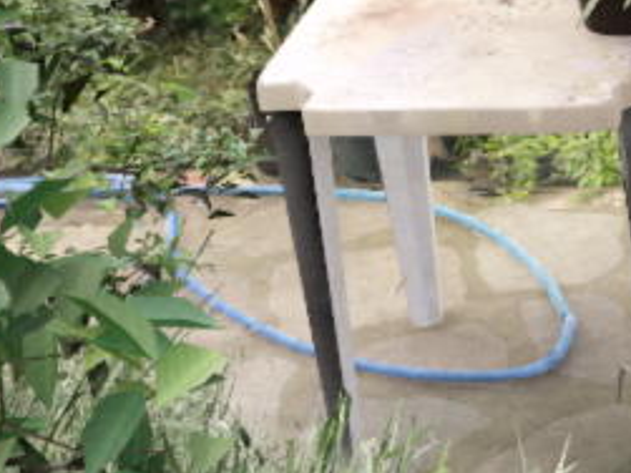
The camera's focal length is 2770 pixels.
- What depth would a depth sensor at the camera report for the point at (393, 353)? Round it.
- 4.9 m
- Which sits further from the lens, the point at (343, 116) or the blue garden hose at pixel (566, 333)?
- the blue garden hose at pixel (566, 333)
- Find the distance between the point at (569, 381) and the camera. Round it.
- 4.7 m
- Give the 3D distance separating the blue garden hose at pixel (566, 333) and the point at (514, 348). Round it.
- 0.1 m
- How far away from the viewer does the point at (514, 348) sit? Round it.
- 4.8 m
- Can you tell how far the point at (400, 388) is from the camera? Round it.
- 4.7 m
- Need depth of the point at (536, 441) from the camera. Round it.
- 4.5 m
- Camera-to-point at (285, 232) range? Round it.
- 5.4 m
